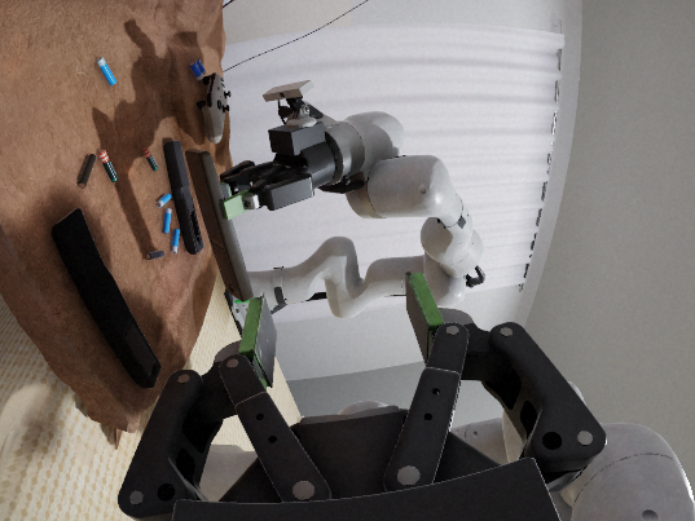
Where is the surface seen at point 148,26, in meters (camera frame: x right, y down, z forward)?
(-0.326, -0.382, 0.408)

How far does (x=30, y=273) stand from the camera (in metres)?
0.211

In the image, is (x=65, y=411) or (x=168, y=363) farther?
(x=168, y=363)

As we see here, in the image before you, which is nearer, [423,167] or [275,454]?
[275,454]

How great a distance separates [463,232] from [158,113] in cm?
57.7

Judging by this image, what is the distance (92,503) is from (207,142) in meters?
0.679

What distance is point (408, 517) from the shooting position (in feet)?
0.104

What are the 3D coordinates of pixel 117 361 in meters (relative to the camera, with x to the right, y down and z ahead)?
(-0.264, 0.118, 0.325)

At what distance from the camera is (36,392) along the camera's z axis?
0.269 m

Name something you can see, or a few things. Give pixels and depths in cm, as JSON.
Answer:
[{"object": "black tv remote", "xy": [82, 254], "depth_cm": 27.3}, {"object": "white game controller", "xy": [215, 106], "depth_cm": 60.4}, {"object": "black remote control", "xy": [179, 193], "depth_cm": 53.5}]

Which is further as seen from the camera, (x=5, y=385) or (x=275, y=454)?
(x=5, y=385)

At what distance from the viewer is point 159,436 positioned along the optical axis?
0.288 feet

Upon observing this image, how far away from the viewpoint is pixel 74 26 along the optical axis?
245 mm

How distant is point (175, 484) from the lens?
0.074m

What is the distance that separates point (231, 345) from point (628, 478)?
28.4 centimetres

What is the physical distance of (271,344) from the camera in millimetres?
148

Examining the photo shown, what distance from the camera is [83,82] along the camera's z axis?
11.14 inches

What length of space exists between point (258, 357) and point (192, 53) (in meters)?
0.694
